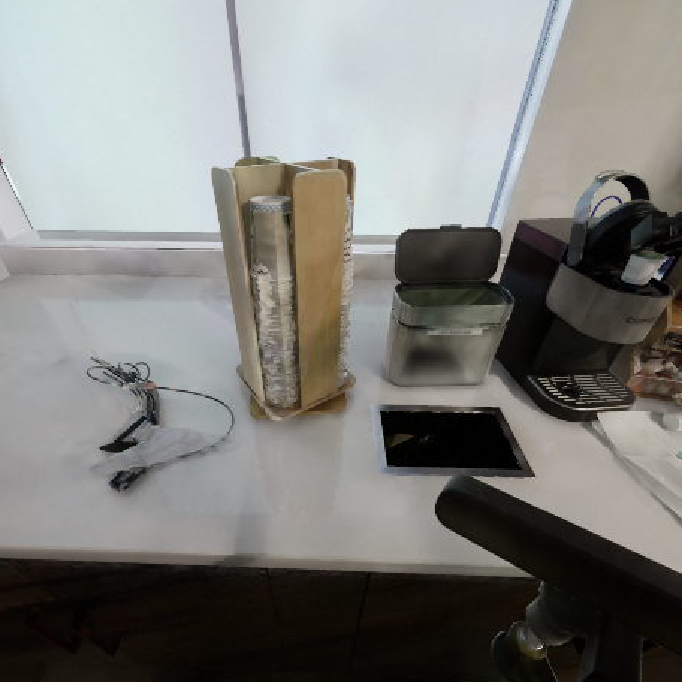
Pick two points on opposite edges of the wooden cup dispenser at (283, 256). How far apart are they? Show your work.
True span: about 46.6 cm
Edges: (283, 161), (283, 420)
Span in pixels = 420 - 161 = 259 px
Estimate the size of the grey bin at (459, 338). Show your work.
True span: about 35.8 cm
Edges: (444, 385), (460, 224)
Span in pixels = sqrt((460 - 444)^2 + (385 - 224)^2) = 162 px
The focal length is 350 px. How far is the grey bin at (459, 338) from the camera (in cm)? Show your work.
Depth = focal length * true span / span in pixels = 350 * 35.8 / 162 = 77.3 cm
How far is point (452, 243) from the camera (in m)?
0.757
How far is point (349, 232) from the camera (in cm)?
59.0
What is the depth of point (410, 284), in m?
0.782
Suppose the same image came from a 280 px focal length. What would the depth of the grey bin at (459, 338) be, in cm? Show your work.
Depth = focal length * true span / span in pixels = 280 * 35.8 / 162 = 61.9 cm
